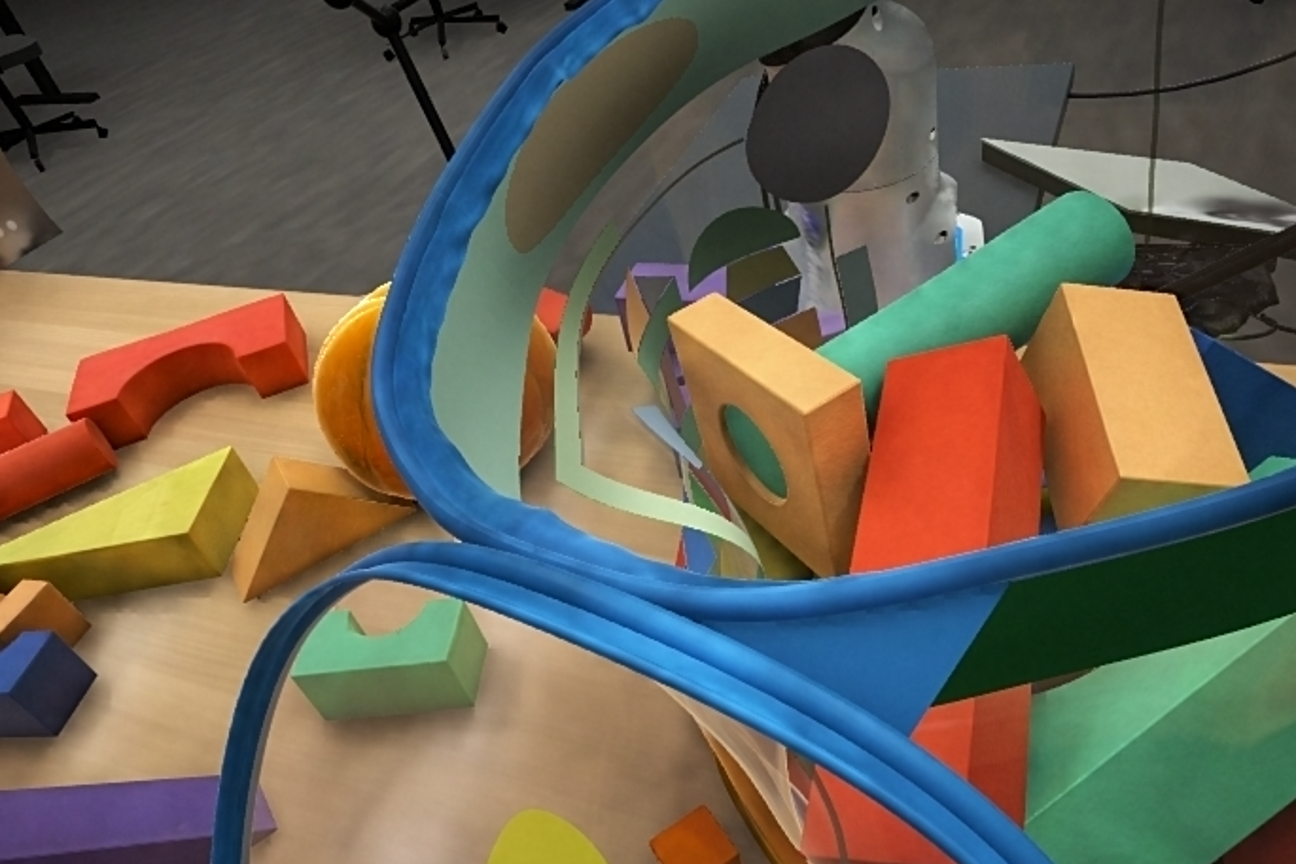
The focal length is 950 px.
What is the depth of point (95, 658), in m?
0.51
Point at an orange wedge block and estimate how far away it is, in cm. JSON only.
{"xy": [299, 498], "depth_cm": 50.5}
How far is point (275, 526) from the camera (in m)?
0.51
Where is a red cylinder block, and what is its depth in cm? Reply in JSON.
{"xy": [42, 481], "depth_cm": 60.7}
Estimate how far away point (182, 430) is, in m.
0.66
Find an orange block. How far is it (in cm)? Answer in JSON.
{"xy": [822, 524], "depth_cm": 28.0}
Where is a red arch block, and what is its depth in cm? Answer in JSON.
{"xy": [150, 373], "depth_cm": 66.4}
